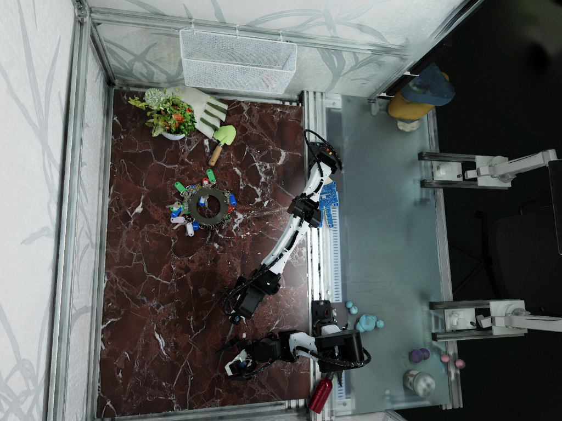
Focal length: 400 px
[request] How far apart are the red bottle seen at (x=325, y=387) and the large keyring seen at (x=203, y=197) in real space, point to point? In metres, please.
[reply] 0.79m
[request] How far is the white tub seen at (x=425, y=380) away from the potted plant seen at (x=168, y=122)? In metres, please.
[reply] 1.27m
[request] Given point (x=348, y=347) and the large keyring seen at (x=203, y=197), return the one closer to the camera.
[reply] point (x=348, y=347)
